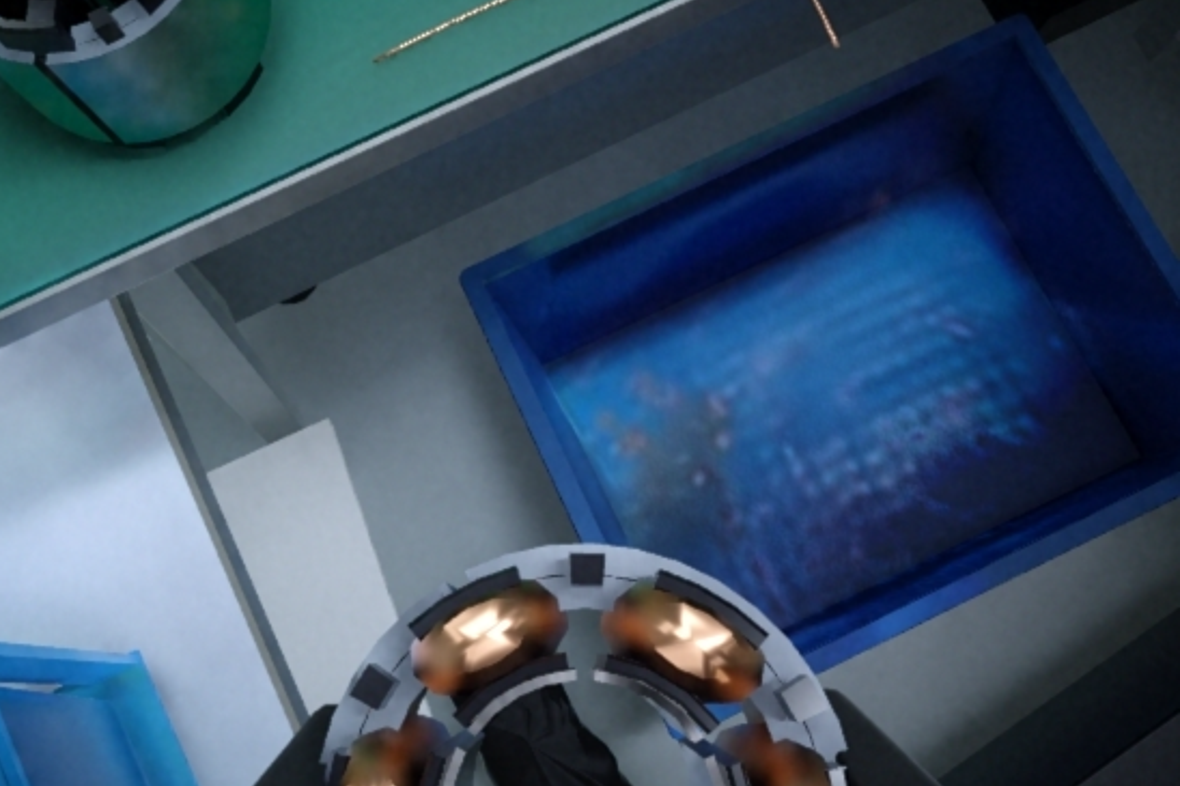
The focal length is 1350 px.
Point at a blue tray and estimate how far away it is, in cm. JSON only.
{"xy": [845, 420], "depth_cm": 106.3}
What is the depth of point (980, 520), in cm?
104.3
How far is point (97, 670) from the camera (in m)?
0.360
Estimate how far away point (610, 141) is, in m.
1.005
